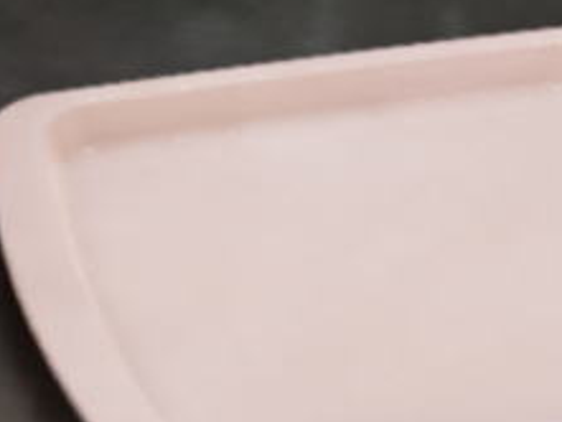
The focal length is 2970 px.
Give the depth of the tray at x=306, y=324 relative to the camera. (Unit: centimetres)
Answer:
Roughly 62.5 cm.
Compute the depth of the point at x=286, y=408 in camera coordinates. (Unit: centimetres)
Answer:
I'd say 60.2 cm.
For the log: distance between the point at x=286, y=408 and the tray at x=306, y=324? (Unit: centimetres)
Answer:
2.9 cm
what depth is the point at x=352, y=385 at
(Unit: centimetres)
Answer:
60.9 cm.
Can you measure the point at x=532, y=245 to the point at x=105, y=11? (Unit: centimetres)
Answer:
About 13.9 cm.
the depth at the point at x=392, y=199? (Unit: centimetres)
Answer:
66.6 cm from the camera.
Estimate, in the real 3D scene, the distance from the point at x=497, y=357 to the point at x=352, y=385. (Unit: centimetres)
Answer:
Roughly 3.2 cm.
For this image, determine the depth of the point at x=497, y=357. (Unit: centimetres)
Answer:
Close to 61.9 cm.
